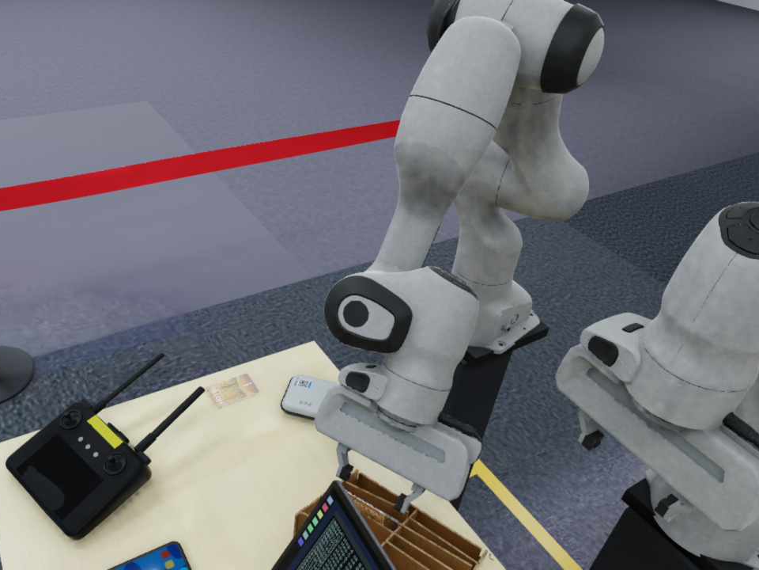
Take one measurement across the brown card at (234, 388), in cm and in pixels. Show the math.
Actual span ≈ 8.5 cm
Edge pixels: (209, 398), (253, 382)
Apparent span = √((253 - 209)² + (398 - 382)²) = 47 px
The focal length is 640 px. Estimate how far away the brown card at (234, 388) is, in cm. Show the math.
Depth = focal length × actual span / apparent span = 640 × 8.5 / 47 = 115.7 cm
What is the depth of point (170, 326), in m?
2.389
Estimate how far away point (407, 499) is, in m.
0.791
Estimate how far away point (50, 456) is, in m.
0.951
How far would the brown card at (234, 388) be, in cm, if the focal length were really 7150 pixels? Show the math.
Depth = focal length × actual span / apparent span = 7150 × 8.5 / 47 = 1293.1 cm
